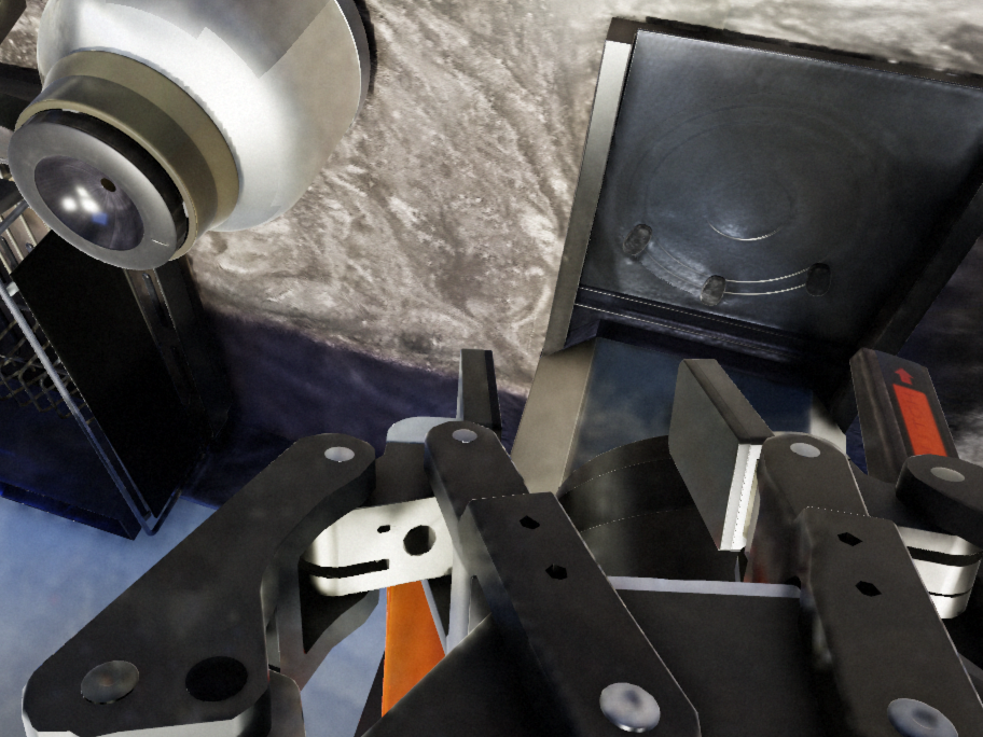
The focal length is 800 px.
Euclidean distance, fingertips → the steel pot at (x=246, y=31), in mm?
~299 mm
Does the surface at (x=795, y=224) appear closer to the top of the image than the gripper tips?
Yes
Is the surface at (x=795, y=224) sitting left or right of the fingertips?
Right
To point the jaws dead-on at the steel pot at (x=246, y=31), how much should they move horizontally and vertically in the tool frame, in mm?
127 mm left, 68 mm up
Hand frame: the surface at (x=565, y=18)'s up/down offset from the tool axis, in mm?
74 mm up
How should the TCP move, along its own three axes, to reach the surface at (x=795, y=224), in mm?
176 mm right, 37 mm down, 309 mm forward
